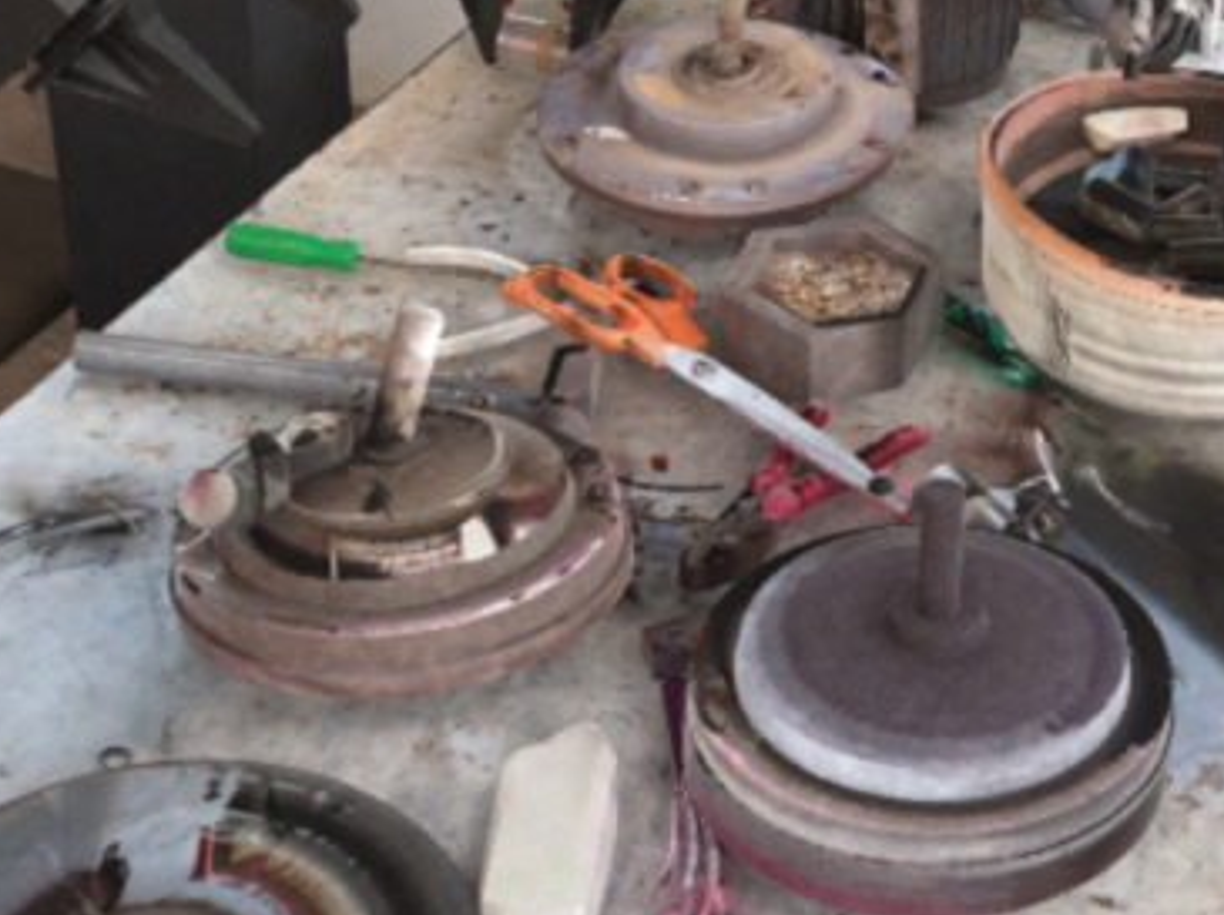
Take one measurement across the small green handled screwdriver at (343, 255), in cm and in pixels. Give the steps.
Physical span ≈ 13.9 cm
Opposite edges: (225, 236), (494, 281)
Apparent span = √((494 − 225)² + (281 − 236)²) = 273 px
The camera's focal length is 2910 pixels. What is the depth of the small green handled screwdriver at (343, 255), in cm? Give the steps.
Depth = focal length × physical span / apparent span = 2910 × 13.9 / 273 = 148.2 cm
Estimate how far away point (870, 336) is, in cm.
138.4
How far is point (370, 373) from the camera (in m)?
1.357
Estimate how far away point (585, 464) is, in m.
1.252
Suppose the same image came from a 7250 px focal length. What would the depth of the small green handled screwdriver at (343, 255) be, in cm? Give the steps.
Depth = focal length × physical span / apparent span = 7250 × 13.9 / 273 = 369.1 cm
